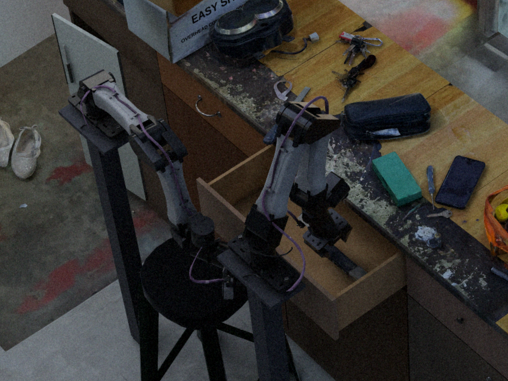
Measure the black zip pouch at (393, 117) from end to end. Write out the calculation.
Real span ~ 22.0 cm
Endpoints: (343, 125), (429, 112)
Span in pixels = sqrt((429 - 343)**2 + (125 - 112)**2) = 87 px
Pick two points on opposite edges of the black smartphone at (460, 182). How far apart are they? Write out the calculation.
Real span ~ 8.2 cm
Endpoints: (445, 175), (474, 189)
Span in pixels = sqrt((474 - 445)**2 + (189 - 175)**2) = 32 px
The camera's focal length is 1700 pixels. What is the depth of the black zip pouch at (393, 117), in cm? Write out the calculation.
Depth = focal length * real span / span in pixels = 1700 * 22.0 / 87 = 429.9 cm
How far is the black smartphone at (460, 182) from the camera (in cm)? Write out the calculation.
Depth = focal length * real span / span in pixels = 1700 * 8.2 / 32 = 435.6 cm
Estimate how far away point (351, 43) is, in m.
4.525
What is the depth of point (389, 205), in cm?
415.1
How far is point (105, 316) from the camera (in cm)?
515.4
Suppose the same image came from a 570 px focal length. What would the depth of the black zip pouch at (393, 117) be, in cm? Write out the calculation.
Depth = focal length * real span / span in pixels = 570 * 22.0 / 87 = 144.1 cm
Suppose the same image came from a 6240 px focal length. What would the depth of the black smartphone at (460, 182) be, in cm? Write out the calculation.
Depth = focal length * real span / span in pixels = 6240 * 8.2 / 32 = 1599.0 cm
